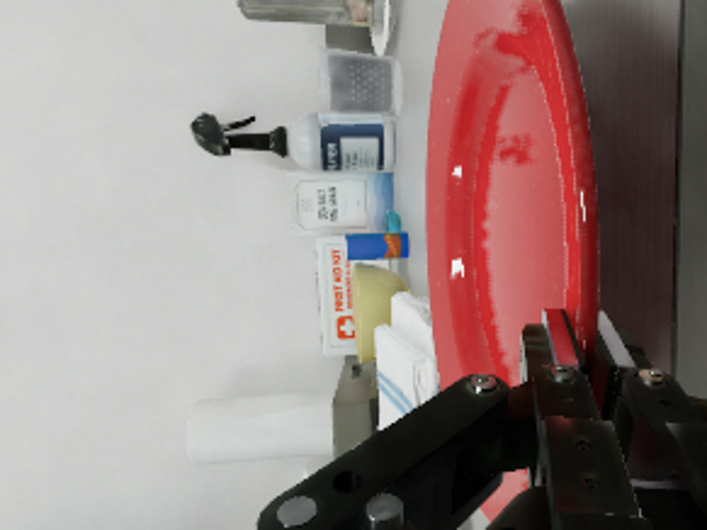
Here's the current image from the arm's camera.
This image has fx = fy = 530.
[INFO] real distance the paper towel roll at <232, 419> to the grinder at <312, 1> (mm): 648
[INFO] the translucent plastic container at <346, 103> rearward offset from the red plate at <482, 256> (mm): 451
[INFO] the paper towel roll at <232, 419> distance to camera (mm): 888
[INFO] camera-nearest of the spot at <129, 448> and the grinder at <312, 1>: grinder at <312, 1>
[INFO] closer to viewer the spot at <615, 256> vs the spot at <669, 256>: spot at <669, 256>
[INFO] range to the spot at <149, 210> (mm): 965
